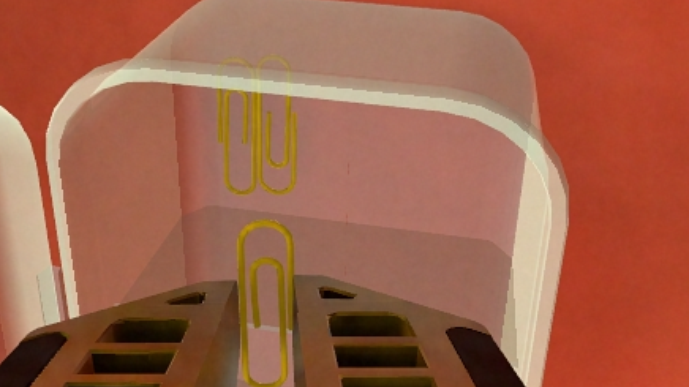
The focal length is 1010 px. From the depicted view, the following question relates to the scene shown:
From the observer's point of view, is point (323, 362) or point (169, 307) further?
point (169, 307)

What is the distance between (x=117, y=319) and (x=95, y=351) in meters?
0.012

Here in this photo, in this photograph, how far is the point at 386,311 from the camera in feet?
0.470

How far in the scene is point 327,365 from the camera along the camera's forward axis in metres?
0.123

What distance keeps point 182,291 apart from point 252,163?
0.076 meters

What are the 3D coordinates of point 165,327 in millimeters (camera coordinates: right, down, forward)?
(-25, 19, 142)

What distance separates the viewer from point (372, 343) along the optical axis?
131 mm

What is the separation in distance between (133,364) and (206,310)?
1.8 centimetres

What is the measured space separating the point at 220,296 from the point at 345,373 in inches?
1.44

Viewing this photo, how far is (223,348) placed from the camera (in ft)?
0.481

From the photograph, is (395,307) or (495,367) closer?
(495,367)

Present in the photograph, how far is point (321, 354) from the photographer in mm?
126

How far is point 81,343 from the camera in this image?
0.430 ft

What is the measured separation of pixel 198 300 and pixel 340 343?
0.105ft

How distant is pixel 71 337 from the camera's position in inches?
5.25

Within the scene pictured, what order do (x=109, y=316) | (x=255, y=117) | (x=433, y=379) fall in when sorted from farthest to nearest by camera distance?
(x=255, y=117) → (x=109, y=316) → (x=433, y=379)

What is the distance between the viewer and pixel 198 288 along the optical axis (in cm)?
15.5

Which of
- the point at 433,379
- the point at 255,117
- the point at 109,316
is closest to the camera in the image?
the point at 433,379

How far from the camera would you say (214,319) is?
14.1cm

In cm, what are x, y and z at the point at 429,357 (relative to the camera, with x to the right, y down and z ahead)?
(1.0, 2.0, 12.6)

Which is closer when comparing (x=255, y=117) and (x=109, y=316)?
(x=109, y=316)

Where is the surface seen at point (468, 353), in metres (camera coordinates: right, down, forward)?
(0.015, 0.020, 0.128)
